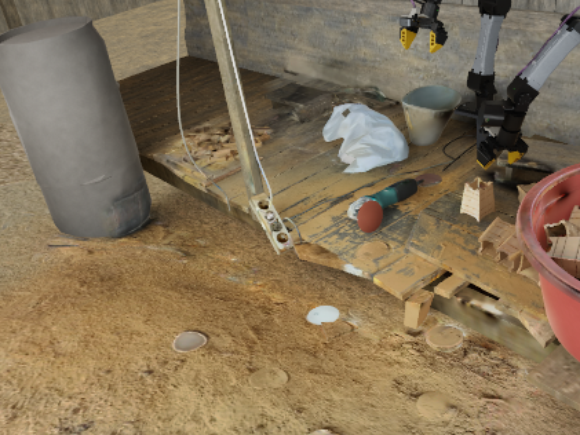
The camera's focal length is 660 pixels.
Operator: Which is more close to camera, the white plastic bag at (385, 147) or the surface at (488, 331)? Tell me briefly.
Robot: It's the surface at (488, 331).
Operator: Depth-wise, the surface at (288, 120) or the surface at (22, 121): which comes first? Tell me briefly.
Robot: It looks like the surface at (22, 121) is nearer.
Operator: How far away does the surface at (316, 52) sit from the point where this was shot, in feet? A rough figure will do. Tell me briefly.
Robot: The surface at (316, 52) sits about 11ft away.
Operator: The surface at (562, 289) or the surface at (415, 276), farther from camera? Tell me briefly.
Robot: Probably the surface at (415, 276).
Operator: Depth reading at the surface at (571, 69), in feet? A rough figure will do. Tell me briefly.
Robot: 8ft from the camera.
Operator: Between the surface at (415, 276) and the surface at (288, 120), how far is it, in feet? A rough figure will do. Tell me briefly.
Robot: That's roughly 5ft.
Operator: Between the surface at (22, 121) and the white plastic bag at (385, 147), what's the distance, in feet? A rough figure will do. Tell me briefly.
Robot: I'd say 5ft.
